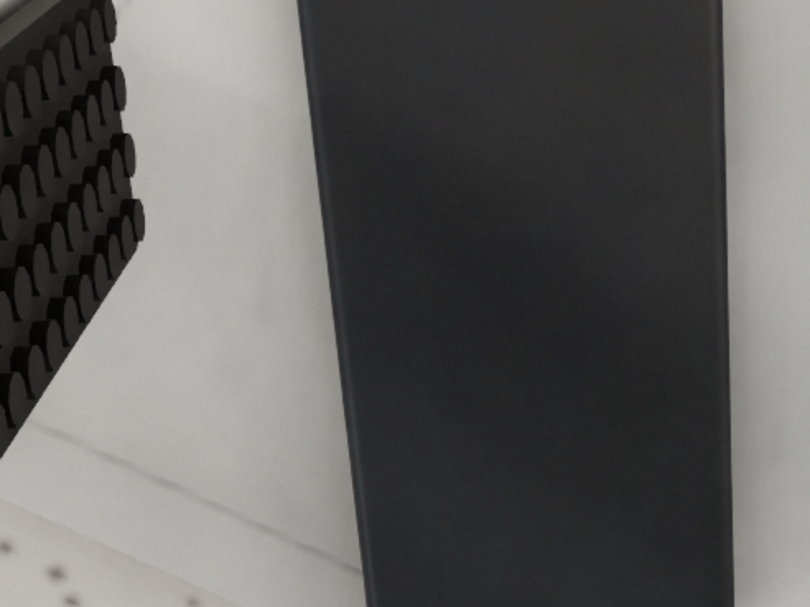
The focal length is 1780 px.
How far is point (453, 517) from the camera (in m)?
0.164
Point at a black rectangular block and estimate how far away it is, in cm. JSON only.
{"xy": [484, 514], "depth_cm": 16.4}
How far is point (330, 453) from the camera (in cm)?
19.1
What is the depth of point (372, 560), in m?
0.166
